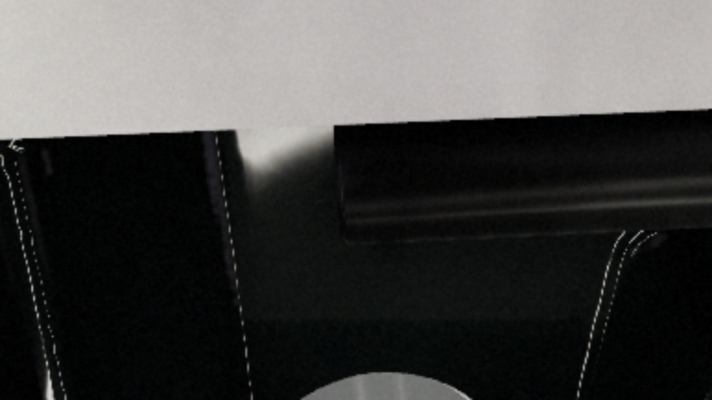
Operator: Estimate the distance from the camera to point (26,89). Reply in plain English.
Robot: The z-distance from the camera to point (26,89) is 99 millimeters.
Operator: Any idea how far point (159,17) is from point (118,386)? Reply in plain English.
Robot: As the crow flies, point (159,17) to point (118,386) is 61 millimeters.
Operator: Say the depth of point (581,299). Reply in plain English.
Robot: Point (581,299) lies at roughly 178 millimeters from the camera.
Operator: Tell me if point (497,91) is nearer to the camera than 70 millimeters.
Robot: No.
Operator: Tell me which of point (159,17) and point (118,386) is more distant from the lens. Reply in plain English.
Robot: From the camera's viewpoint, the farther of point (159,17) and point (118,386) is point (118,386).
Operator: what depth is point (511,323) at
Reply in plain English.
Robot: The distance between the camera and point (511,323) comes out to 181 millimeters.
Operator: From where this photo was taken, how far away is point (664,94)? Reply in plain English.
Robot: From the viewpoint of this photo, point (664,94) is 100 millimeters away.
